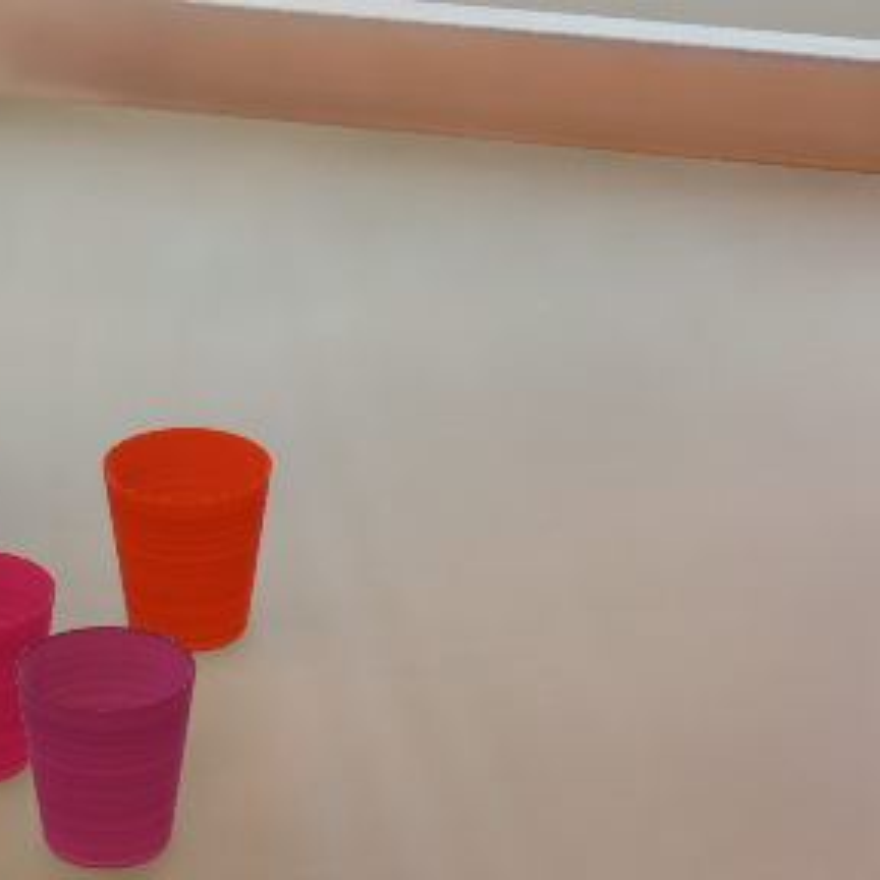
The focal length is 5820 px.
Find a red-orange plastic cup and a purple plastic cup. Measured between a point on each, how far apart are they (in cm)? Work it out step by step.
Red-orange plastic cup: at (163, 487), depth ≈ 263.5 cm
Purple plastic cup: at (90, 786), depth ≈ 241.0 cm
Offset across the image ≈ 12.7 cm
Depth offset = 263.5 - 241.0 = 22.5 cm
Total distance = √(offset across the image² + depth offset²) = √(12.7² + 22.5²) = 25.8 cm
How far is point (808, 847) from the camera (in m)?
2.446
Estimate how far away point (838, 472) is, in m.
2.767
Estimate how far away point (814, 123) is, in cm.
309.3
